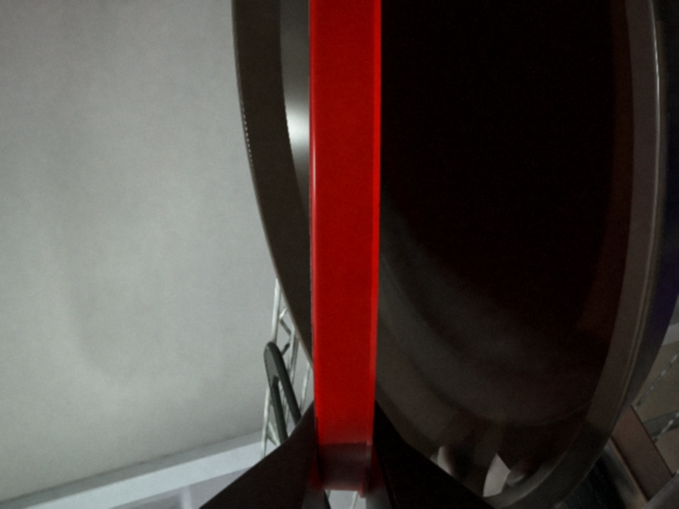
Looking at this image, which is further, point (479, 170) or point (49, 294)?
point (49, 294)

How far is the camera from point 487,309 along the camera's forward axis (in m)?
0.24

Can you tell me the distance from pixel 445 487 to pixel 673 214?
63 millimetres

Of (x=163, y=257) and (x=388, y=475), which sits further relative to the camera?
(x=163, y=257)

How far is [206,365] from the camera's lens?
889 millimetres

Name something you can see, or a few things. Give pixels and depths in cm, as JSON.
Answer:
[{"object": "round red lid", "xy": [355, 299], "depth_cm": 11.6}]

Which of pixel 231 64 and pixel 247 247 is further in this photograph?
pixel 247 247

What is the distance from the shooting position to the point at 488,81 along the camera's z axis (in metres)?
0.21

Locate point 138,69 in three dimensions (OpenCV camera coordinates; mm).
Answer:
(-184, -170, 639)

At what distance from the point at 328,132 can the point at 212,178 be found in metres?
0.64

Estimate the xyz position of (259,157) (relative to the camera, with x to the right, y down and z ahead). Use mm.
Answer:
(-39, -47, 338)

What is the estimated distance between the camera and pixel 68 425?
85.7 cm

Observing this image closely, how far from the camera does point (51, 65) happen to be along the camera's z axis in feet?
2.00

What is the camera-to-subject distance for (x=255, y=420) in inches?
38.88

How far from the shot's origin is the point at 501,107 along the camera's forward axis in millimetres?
207

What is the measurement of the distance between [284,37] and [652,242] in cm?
24.2

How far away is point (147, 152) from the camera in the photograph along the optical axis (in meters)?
0.69

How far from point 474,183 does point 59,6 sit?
48.8 centimetres
